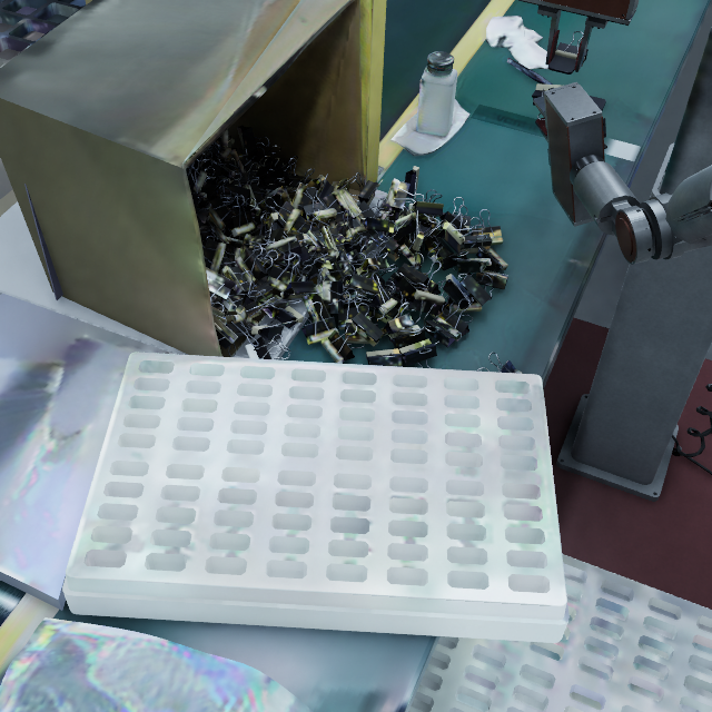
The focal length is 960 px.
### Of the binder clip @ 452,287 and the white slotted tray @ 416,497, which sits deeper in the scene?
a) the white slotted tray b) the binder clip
b)

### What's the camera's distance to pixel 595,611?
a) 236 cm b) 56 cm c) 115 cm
c)

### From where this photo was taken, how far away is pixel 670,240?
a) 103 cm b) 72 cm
a)

